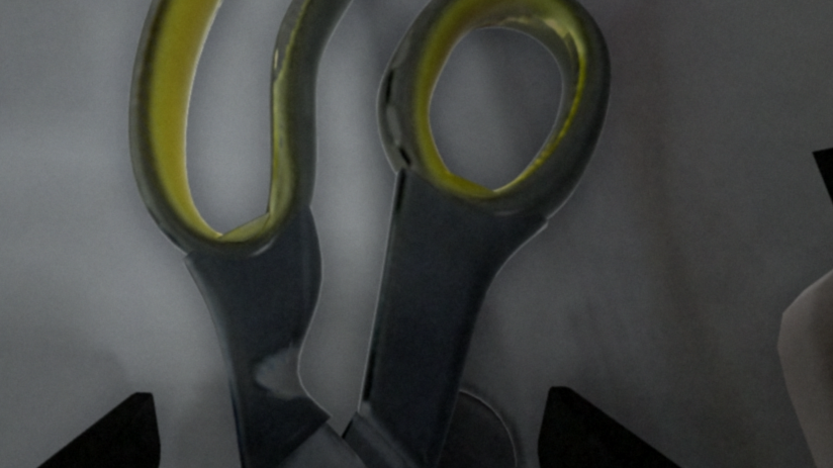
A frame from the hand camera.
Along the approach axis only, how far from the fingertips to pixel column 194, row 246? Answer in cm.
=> 1.9
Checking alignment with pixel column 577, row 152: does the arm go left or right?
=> right
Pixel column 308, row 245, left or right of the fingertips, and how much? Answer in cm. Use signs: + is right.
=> -0.7
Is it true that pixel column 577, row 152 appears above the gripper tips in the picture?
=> yes
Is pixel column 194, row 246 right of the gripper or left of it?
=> left
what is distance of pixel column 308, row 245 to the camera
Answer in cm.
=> 12.4
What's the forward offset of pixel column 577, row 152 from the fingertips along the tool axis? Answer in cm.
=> 3.2
